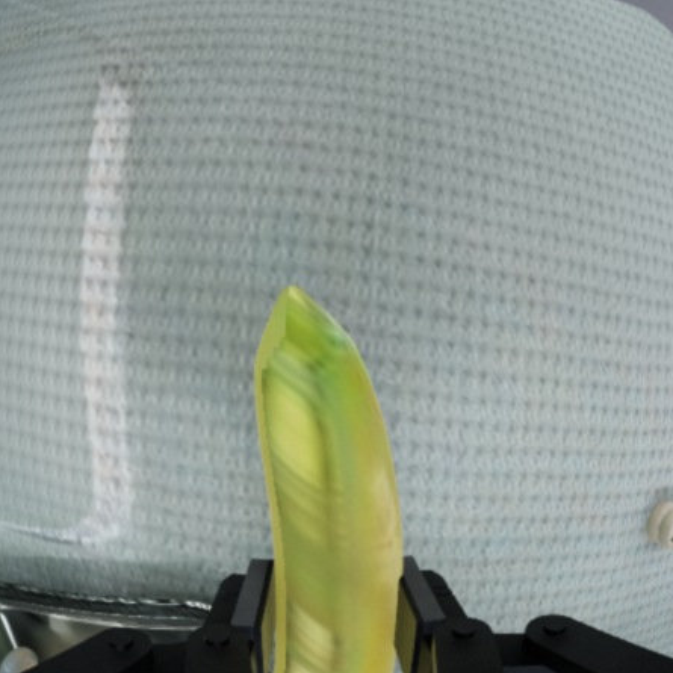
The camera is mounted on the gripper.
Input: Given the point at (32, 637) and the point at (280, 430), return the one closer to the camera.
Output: The nearer one is the point at (280, 430).
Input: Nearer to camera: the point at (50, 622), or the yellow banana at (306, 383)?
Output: It's the yellow banana at (306, 383).
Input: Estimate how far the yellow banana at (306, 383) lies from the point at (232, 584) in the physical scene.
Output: It's about 60 mm.
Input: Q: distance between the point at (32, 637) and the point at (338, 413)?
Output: I'd say 251 mm.
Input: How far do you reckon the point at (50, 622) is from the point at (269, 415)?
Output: Estimated: 215 mm.
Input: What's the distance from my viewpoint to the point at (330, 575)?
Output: Approximately 92 mm.
